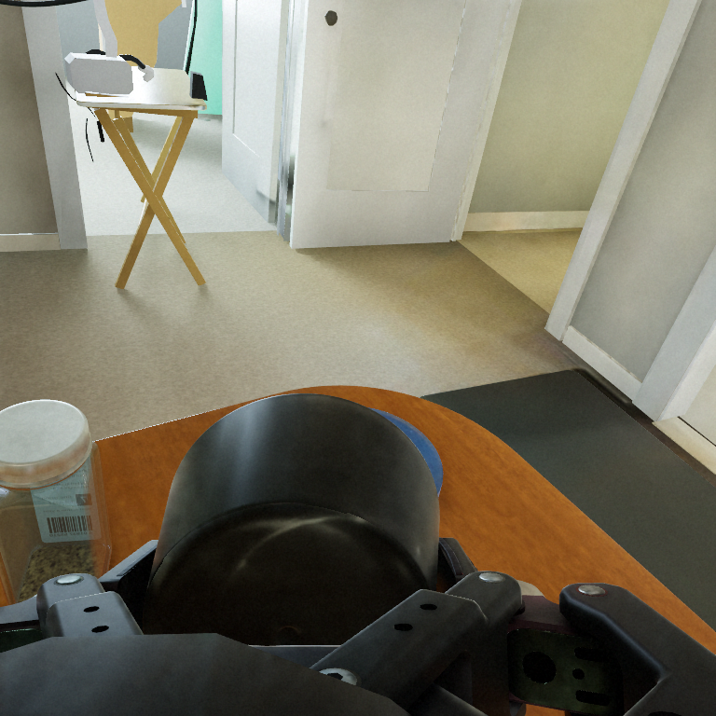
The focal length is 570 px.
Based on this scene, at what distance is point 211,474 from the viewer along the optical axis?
13.0 cm

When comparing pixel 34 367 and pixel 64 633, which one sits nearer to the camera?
pixel 64 633

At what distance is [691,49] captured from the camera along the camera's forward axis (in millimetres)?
1622

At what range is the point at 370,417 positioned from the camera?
14.4 centimetres

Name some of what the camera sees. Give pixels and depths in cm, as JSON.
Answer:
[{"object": "white-lidded container", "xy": [48, 447], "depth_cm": 23.8}]

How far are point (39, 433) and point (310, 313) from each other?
1.863m

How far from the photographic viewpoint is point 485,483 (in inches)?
16.10

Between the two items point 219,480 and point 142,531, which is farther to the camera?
point 142,531

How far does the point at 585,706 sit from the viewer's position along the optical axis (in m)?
0.106

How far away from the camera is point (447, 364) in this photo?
193.9 cm

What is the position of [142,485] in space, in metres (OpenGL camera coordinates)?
(-0.138, -0.081, -0.364)

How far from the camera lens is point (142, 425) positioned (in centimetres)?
149.5

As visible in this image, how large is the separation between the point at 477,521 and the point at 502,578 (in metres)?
0.275

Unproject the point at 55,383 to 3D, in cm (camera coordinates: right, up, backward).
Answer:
(-84.0, -7.1, -158.3)

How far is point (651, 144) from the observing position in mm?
1770

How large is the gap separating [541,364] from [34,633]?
2050 millimetres

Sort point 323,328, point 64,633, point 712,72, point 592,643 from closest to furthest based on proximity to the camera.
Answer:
point 64,633
point 592,643
point 712,72
point 323,328

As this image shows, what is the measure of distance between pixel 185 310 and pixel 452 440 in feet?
5.593
